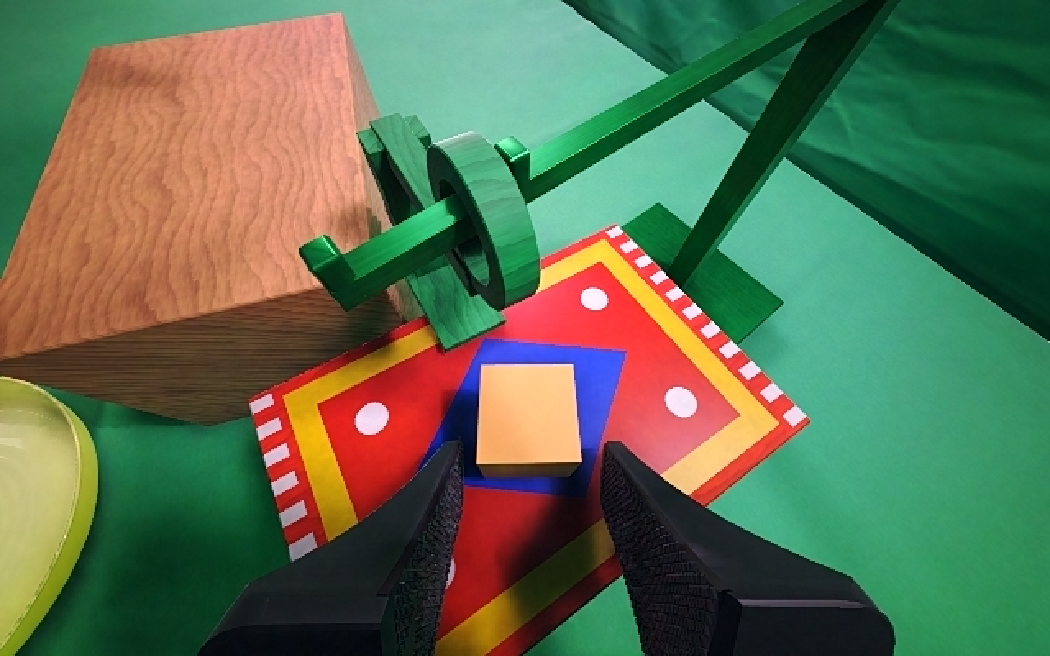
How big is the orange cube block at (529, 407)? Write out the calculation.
Actual size ≈ 3.7 cm
Endpoints: (529, 364), (529, 477)
Size in the image = 477 - 364 = 113 px
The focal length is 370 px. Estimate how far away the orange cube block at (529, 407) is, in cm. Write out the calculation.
Distance = focal length · actual size / size in the image = 370 · 3.7 / 113 = 12.1 cm
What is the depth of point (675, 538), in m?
0.07
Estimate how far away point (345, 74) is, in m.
0.20
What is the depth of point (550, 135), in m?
0.34
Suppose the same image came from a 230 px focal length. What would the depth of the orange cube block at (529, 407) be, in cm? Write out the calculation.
Distance = focal length · actual size / size in the image = 230 · 3.7 / 113 = 7.5 cm
